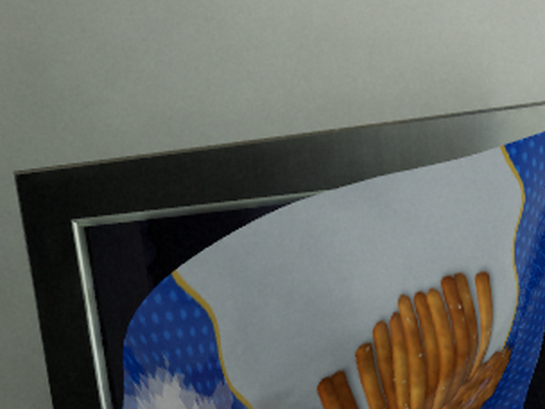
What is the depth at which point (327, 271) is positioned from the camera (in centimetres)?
14.5

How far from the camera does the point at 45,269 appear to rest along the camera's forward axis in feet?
0.839

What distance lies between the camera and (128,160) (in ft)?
0.820

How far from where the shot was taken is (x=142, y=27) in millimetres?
247

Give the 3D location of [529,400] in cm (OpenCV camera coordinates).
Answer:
(17.5, 13.6, 60.9)

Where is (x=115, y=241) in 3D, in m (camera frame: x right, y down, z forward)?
(-0.053, 0.012, 0.289)

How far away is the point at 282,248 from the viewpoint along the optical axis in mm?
141

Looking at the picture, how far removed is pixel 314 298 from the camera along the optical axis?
144 mm

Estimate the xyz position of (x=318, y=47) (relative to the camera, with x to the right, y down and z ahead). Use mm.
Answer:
(12, -42, 243)

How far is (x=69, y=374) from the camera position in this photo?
0.258 metres

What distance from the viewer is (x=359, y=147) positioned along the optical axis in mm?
243

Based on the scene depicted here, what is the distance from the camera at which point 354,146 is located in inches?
9.58
